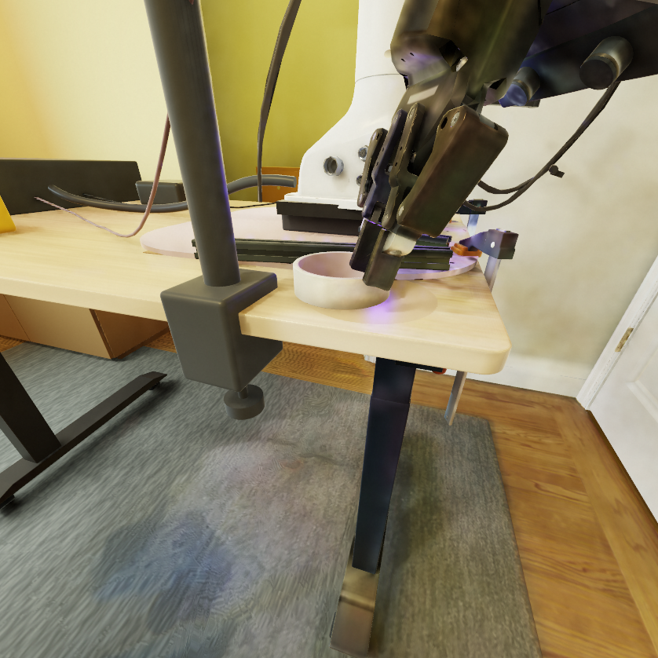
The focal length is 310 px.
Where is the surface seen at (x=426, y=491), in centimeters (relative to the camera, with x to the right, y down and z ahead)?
(31.3, 53.1, 92.9)

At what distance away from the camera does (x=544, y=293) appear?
1.242m

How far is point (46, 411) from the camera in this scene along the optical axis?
124.8 centimetres

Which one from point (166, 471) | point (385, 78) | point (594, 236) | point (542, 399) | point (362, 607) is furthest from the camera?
point (542, 399)

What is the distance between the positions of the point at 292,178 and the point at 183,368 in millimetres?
375

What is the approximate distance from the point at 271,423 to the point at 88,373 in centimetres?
98.8

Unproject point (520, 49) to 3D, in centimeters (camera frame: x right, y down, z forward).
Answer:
(10.1, -14.5, 17.6)

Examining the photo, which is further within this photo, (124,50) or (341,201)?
(124,50)

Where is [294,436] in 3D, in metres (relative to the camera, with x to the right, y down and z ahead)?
(-0.131, 0.421, 1.137)

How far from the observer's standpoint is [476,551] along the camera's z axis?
30.27 inches

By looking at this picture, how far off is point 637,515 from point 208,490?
1330 mm

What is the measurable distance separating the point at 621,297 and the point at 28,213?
5.858 feet

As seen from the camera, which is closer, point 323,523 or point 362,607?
point 362,607

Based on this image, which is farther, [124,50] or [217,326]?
[124,50]

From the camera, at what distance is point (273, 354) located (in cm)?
30.0

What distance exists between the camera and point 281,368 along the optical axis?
1.553 m

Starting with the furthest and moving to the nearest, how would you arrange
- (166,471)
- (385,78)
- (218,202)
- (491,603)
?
(166,471) → (491,603) → (385,78) → (218,202)

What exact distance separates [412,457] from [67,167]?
1.225m

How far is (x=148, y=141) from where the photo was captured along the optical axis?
1496 mm

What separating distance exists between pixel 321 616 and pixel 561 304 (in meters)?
1.357

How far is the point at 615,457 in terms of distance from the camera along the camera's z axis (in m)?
1.065

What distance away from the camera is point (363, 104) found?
41.0 centimetres

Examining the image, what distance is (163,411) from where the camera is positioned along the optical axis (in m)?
1.255
